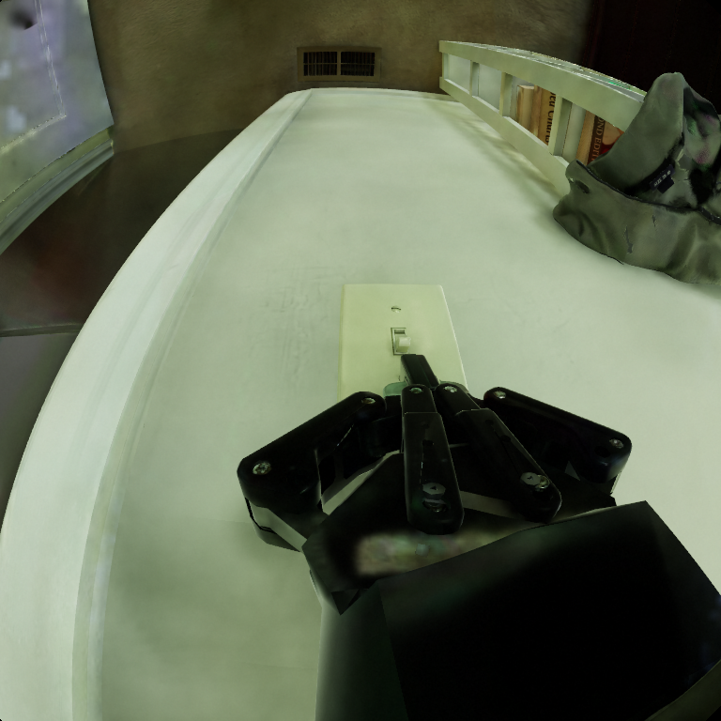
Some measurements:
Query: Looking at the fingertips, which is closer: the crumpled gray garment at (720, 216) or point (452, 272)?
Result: Point (452, 272)
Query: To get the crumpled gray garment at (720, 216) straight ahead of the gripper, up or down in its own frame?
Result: Up
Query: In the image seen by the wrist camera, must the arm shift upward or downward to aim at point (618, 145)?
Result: Up
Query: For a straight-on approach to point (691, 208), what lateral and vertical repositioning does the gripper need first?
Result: 36.6 cm to the right, 14.9 cm up
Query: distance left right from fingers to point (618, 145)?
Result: 25.1 cm to the right
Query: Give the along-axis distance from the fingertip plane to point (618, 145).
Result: 13.8 cm
